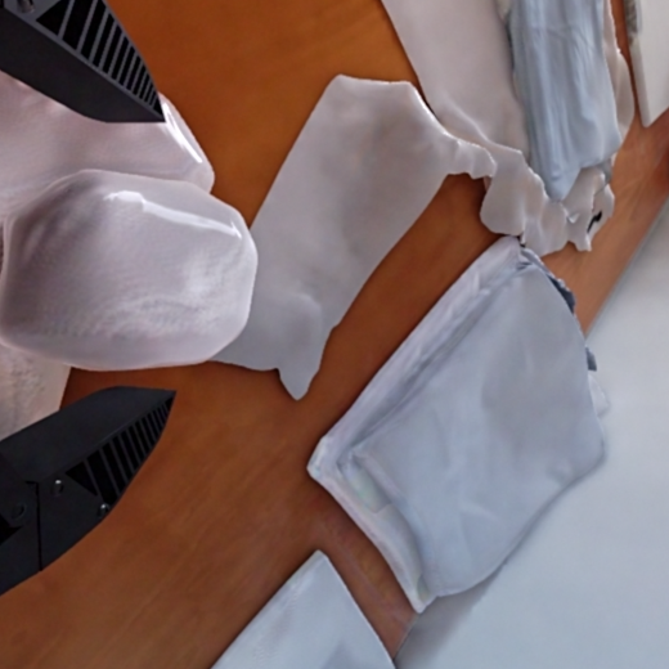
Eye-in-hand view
By my estimate, the spot at pixel (511, 66) is 43 centimeters from the camera.
The spot at pixel (559, 236) and the spot at pixel (418, 376) differ in depth, and the closer of them is the spot at pixel (418, 376).
Between the spot at pixel (530, 398) and the spot at pixel (98, 284), the one closer to the camera is the spot at pixel (98, 284).
The spot at pixel (313, 371) lies at roughly 33 centimeters from the camera.
As the crow flies, the spot at pixel (530, 398) to the spot at pixel (559, 236) is 23 centimeters.
A straight line from the spot at pixel (517, 122) to the spot at pixel (418, 376) would be 31 centimeters long.
